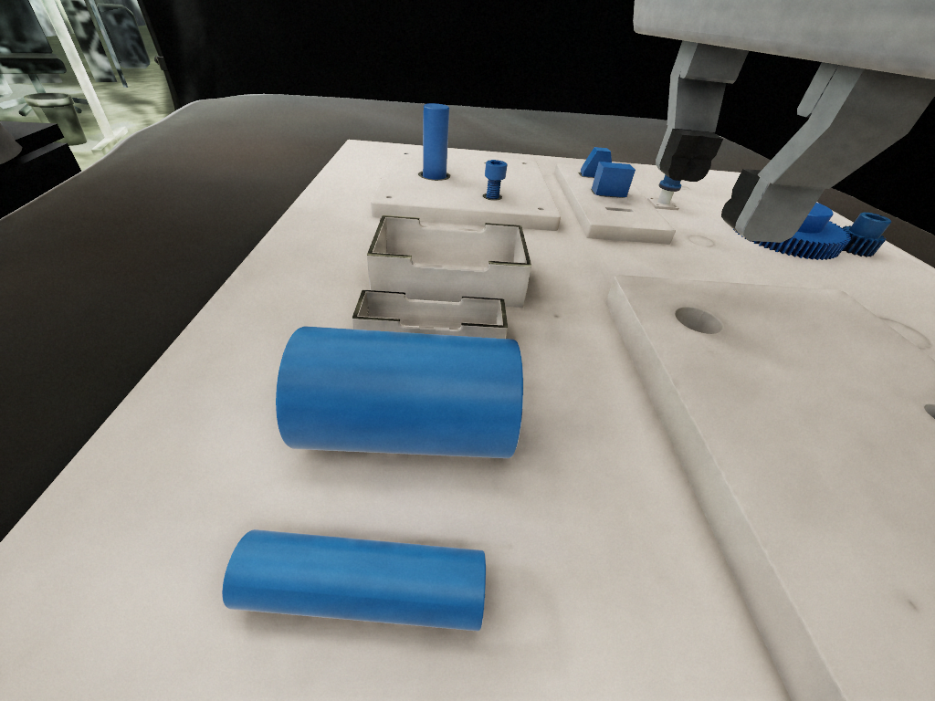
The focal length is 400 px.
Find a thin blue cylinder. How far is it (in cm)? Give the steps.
Pixel: (396, 596)
Endpoints: (226, 567), (485, 591)
Size in the image = sqrt((485 - 226)^2 + (591 - 567)^2) = 260 px
Actual size ≈ 4.9 cm
Distance = focal length * actual size / size in the image = 400 * 4.9 / 260 = 7.5 cm
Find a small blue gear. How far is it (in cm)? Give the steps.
Pixel: (869, 229)
Endpoints: (857, 254), (870, 212)
Size in the image = sqrt((870 - 857)^2 + (254 - 212)^2) = 44 px
Actual size ≈ 2.6 cm
Distance = focal length * actual size / size in the image = 400 * 2.6 / 44 = 23.6 cm
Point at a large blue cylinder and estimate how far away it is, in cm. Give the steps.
Pixel: (378, 399)
Endpoints: (276, 386), (523, 401)
Size in the image = sqrt((523 - 276)^2 + (401 - 386)^2) = 247 px
Actual size ≈ 5.7 cm
Distance = focal length * actual size / size in the image = 400 * 5.7 / 247 = 9.2 cm
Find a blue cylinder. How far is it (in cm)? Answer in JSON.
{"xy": [432, 147], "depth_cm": 25.3}
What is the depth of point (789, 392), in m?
0.127
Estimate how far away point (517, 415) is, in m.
0.096
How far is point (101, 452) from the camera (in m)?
0.107
